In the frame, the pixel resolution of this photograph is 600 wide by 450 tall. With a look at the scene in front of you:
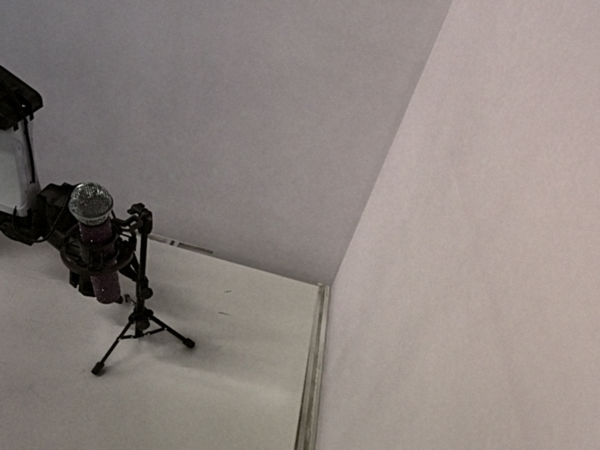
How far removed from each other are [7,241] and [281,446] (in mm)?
697

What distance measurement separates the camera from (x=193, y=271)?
1.081 m

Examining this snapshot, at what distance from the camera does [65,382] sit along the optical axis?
82.0cm

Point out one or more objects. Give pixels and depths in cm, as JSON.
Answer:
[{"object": "purple glitter microphone", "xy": [96, 206], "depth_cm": 60.1}, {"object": "black tripod stand", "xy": [140, 310], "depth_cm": 86.0}]

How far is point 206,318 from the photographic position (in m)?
0.992

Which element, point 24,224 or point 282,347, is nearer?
point 24,224

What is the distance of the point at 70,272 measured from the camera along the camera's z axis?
83.8 centimetres

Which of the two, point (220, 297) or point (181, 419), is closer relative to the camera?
point (181, 419)

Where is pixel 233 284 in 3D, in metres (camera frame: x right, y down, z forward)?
(-0.147, 0.131, 1.080)

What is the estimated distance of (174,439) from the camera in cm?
79.2

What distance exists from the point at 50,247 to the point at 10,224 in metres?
0.191

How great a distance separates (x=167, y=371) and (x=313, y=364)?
294 mm

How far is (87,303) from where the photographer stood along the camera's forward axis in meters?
0.951

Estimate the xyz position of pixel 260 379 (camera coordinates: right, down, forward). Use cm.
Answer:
(-7.4, 29.0, 91.3)

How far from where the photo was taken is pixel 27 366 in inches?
32.50

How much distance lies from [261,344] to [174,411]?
215 millimetres

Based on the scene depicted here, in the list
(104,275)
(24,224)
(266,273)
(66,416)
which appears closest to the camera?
(104,275)

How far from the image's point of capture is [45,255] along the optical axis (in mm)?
1016
